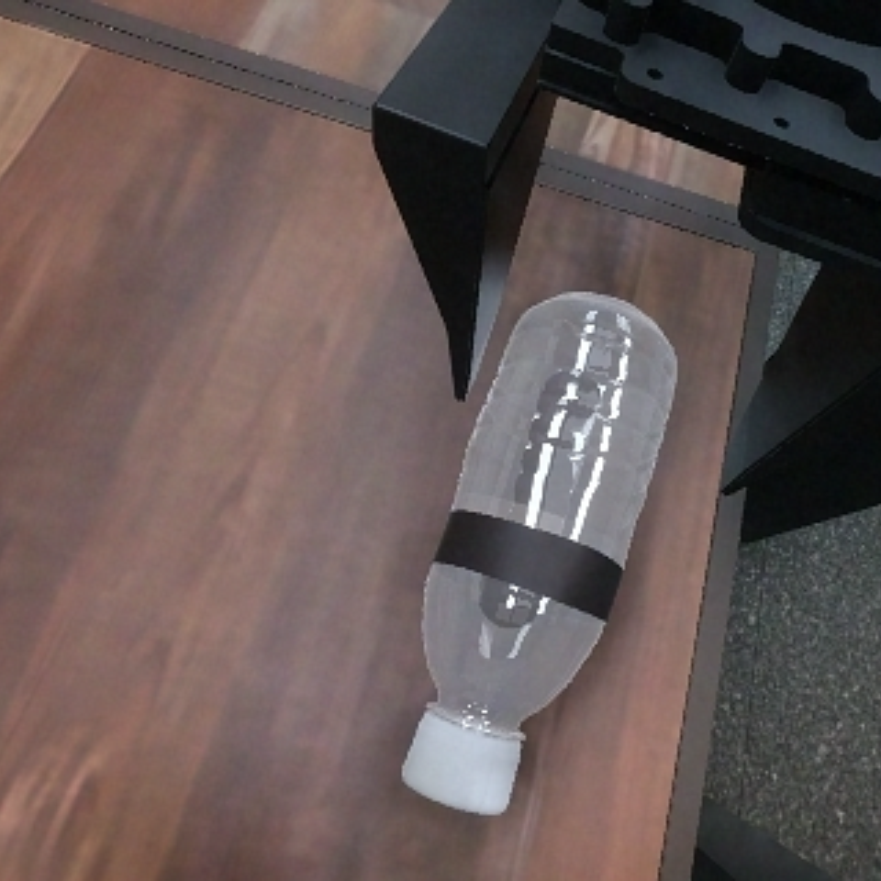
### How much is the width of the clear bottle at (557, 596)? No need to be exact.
Approximately 6 cm.

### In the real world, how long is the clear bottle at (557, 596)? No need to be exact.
Approximately 14 cm.

